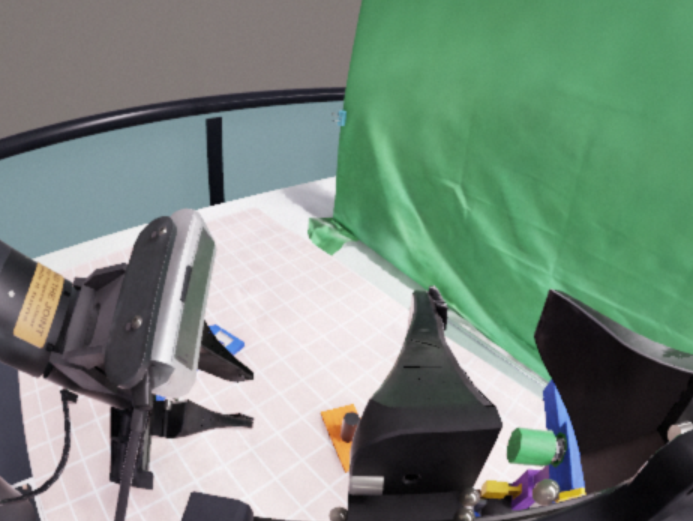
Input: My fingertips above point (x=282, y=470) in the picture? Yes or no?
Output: Yes.
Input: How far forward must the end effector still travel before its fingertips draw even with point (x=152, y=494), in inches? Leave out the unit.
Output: 2.4
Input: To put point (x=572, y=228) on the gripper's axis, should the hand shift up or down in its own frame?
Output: down
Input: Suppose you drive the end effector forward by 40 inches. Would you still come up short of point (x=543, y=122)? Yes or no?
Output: No.
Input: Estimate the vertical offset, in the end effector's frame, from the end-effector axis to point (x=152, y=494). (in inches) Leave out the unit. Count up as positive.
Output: -12.2
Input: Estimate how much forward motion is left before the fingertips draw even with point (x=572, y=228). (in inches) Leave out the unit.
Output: 13.0
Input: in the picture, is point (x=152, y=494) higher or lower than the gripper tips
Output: Lower.
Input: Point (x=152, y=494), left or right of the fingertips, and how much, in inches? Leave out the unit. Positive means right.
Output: -10.5
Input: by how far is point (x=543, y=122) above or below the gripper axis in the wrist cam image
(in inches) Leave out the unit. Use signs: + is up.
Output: +1.8
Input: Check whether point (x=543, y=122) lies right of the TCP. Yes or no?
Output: Yes.
